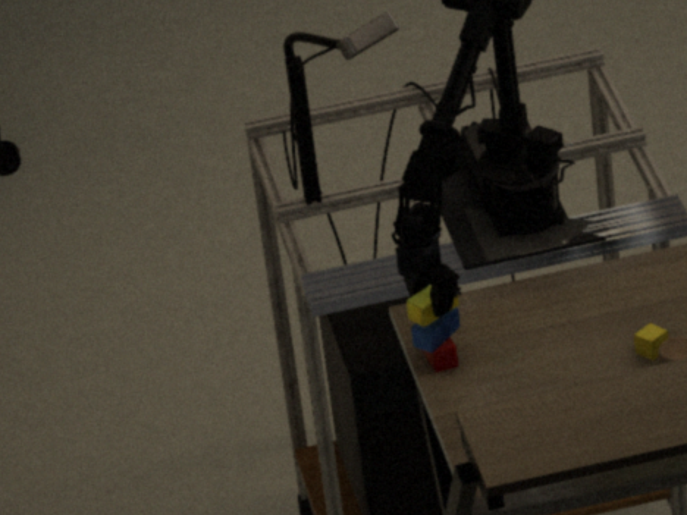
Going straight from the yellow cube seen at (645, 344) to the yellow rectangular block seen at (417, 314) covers 0.28 m.
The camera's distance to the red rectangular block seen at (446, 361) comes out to 4.51 m.
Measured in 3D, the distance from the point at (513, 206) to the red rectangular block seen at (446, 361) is 0.27 m.
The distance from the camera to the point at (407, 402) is 4.99 m.
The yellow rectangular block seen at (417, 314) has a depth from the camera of 4.48 m.
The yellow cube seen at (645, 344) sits 4.48 m from the camera.
